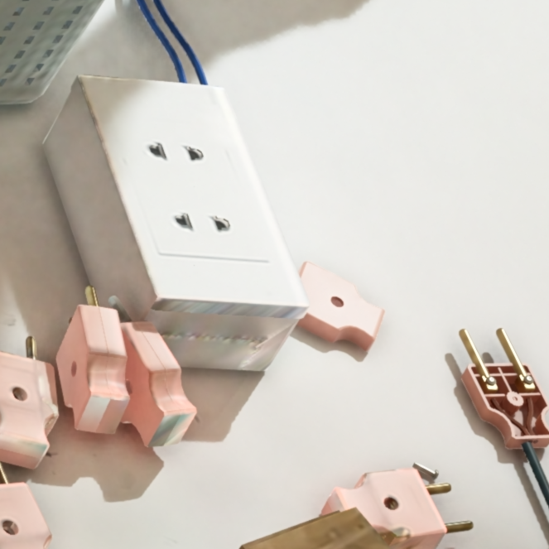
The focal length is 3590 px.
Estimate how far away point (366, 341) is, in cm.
147.7
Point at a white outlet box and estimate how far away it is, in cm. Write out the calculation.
Location: (156, 173)
Edges: (114, 77), (230, 369)
Apparent size = √((230 - 114)² + (369 - 77)²) = 314 px
True size ≈ 13.1 cm
Distance from the camera = focal length · true size / apparent size = 3590 · 13.1 / 314 = 149.8 cm
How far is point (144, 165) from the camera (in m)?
1.444
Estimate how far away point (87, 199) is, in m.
1.452
